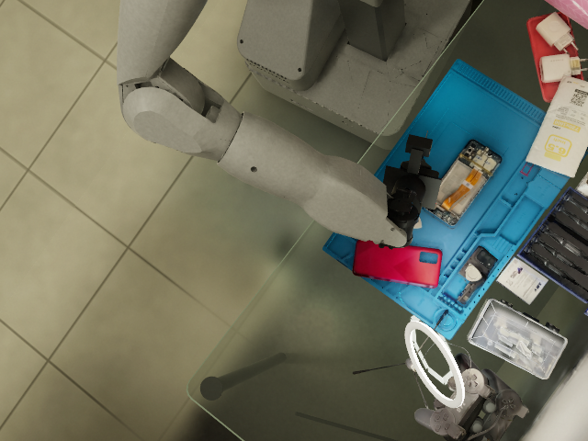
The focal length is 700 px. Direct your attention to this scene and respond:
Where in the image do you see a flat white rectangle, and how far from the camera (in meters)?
[529,281], 1.328 meters

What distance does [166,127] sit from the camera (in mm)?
1044

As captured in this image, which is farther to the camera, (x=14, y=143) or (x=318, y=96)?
(x=14, y=143)

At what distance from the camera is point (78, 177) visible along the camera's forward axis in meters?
2.331

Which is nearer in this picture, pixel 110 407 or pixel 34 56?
pixel 110 407

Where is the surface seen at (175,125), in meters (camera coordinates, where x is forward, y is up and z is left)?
(1.039, 0.140, 0.174)

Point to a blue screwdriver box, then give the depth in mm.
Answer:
[563, 225], 1327 mm

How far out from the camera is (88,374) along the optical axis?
2252 millimetres

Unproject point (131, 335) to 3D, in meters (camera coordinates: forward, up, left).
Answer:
(2.240, -0.367, 0.516)

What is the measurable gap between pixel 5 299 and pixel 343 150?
1217mm

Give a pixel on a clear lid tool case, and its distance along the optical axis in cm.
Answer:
(534,349), 127.6 cm

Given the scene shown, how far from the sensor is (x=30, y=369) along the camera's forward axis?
2.288 m

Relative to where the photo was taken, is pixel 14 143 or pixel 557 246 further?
pixel 14 143

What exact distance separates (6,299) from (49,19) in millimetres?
961

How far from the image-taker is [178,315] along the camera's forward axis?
2.220 metres

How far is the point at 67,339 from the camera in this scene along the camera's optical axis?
7.470ft

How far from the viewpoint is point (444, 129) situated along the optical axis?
1390mm

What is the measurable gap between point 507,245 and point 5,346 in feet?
5.592

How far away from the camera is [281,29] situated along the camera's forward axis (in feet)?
6.003

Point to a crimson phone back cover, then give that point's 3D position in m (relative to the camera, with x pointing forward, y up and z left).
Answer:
(427, 276), at (1.356, -0.107, -0.257)

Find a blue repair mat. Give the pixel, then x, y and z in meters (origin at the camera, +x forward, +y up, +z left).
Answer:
(505,128), at (1.368, 0.179, -0.412)

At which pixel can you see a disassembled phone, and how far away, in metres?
[470,183], 1.362 metres

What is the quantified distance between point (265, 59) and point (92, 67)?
2.547ft
